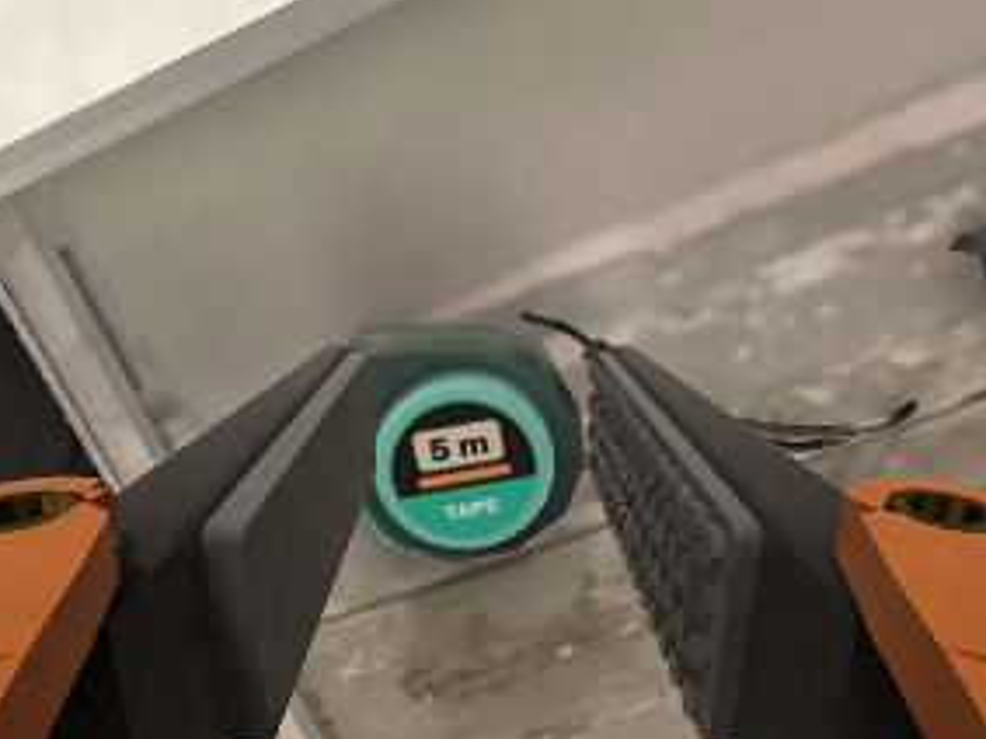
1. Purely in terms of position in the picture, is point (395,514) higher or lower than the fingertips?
lower
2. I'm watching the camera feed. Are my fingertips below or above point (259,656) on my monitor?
above
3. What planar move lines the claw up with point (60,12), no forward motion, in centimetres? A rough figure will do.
9 left; 7 up
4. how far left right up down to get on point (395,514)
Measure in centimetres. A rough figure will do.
2 left; 4 down
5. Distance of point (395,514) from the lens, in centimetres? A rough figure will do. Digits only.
18
